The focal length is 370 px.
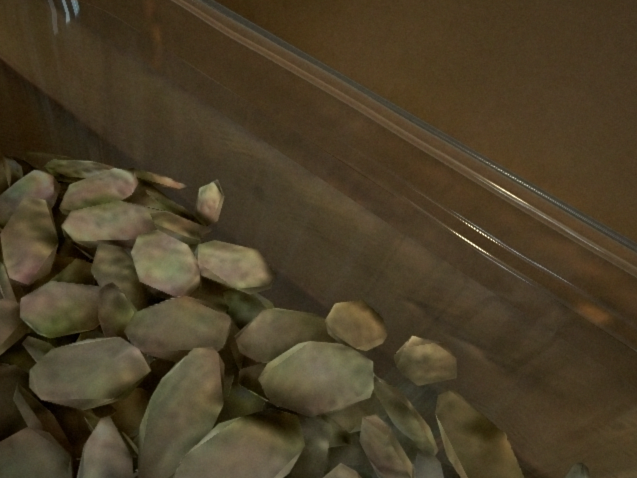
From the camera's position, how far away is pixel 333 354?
0.07 meters

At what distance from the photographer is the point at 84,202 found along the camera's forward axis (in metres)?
0.08

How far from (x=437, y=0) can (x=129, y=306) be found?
75 mm

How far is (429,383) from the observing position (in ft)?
0.25

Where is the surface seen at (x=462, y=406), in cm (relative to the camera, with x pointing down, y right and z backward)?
(3.2, 2.8, -7.1)

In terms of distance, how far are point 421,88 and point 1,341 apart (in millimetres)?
84

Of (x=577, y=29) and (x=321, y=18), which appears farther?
(x=321, y=18)

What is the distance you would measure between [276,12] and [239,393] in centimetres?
7.7

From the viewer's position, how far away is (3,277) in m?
0.07

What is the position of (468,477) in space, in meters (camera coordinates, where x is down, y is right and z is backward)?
(0.043, 0.027, -0.066)

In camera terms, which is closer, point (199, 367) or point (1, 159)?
point (199, 367)

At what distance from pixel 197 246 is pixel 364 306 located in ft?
0.12

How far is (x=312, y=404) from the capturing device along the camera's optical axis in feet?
0.21

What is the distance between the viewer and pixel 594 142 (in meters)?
0.06

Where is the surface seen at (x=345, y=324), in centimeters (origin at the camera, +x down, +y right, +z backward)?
(1.6, 0.5, -7.2)

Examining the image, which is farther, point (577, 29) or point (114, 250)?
point (114, 250)

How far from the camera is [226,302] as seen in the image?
0.08 meters

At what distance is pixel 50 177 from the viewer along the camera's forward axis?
0.09 meters

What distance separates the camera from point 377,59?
71 millimetres

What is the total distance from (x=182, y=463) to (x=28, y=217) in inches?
2.19
